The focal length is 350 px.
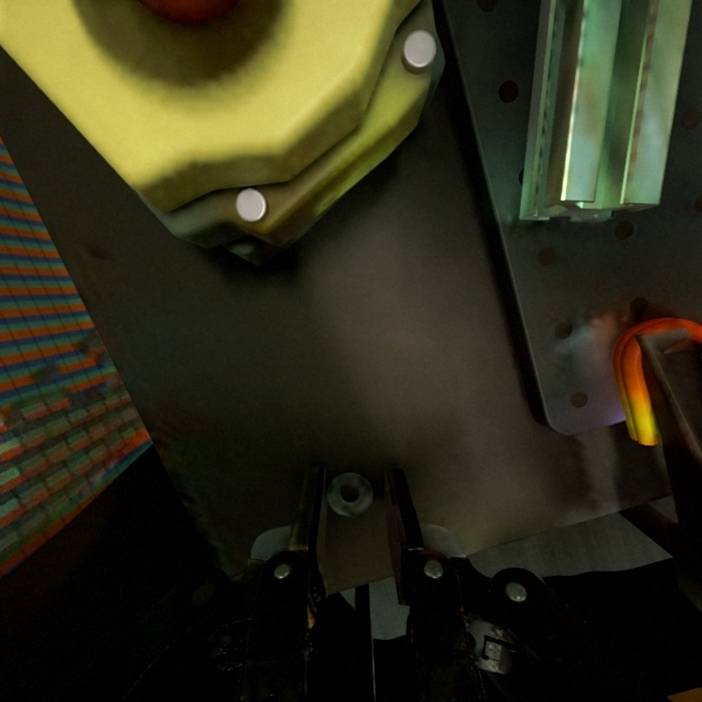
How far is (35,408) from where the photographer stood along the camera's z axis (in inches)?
23.26

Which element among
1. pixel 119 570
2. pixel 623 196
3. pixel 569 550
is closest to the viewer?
pixel 623 196

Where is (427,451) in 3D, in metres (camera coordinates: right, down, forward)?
(0.030, 0.040, 0.140)

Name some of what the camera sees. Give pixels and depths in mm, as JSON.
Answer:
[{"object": "washer", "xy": [351, 475], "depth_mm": 139}]

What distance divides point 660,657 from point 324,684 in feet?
2.61

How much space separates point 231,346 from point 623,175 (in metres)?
0.13

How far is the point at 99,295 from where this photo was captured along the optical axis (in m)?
0.13

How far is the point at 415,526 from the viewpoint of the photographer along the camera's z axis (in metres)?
0.11

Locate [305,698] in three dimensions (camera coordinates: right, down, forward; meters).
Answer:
(-0.008, 0.063, 0.064)

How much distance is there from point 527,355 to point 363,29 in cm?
10.2

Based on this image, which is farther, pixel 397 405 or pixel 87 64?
pixel 397 405

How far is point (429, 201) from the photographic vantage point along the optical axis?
0.408 ft

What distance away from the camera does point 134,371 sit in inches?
5.35

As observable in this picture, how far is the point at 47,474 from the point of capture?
0.57 m

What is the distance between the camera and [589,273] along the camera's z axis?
0.12 metres

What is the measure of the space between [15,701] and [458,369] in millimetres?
595

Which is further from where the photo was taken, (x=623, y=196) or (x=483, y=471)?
(x=483, y=471)

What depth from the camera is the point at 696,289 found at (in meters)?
0.12
